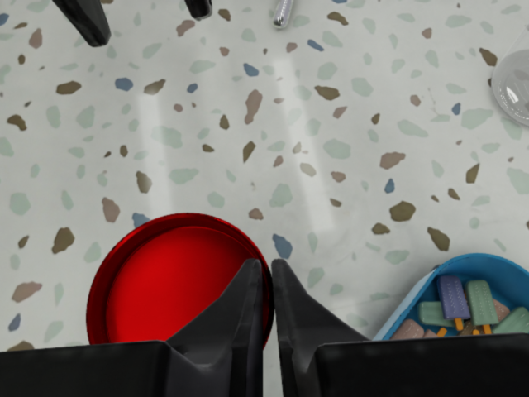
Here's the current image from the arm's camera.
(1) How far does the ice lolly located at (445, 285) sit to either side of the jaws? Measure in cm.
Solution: right 11
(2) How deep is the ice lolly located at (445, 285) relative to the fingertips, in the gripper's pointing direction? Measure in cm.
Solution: 5
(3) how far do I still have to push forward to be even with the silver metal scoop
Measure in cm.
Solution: 27
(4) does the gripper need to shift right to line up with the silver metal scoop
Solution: Yes.
